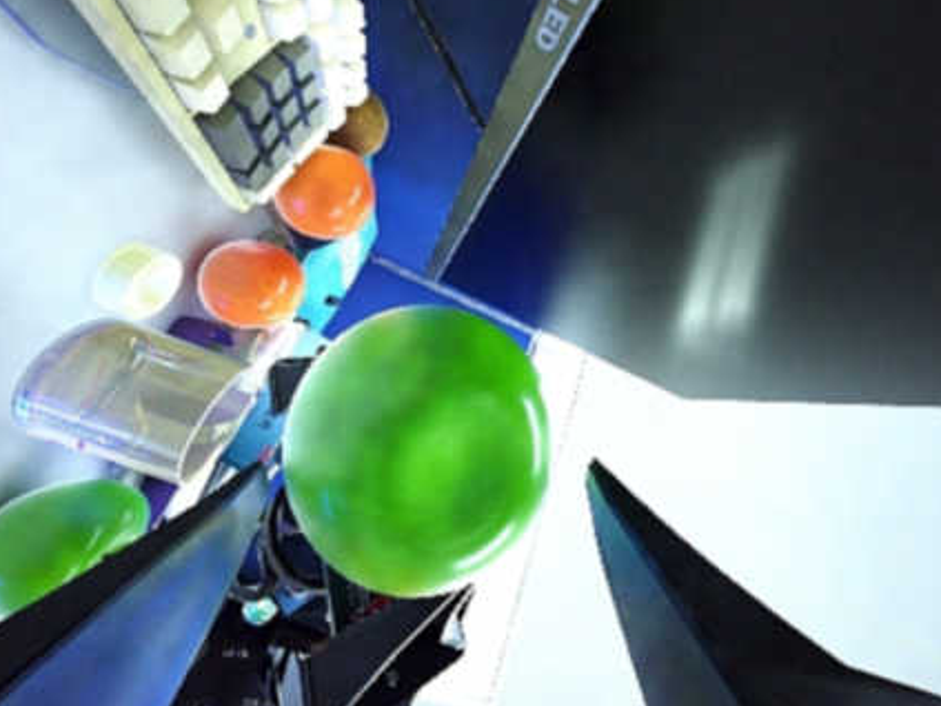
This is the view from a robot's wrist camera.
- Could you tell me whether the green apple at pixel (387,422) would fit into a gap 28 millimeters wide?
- Nope.
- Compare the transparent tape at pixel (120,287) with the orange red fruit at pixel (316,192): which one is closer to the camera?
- In this photo, of the transparent tape at pixel (120,287) and the orange red fruit at pixel (316,192), the one closer to the camera is the transparent tape.
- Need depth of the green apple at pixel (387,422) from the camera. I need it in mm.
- Seen from the camera, the green apple at pixel (387,422) lies at a depth of 78 millimeters.
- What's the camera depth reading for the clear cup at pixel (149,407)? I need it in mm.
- The camera is separated from the clear cup at pixel (149,407) by 204 millimeters.
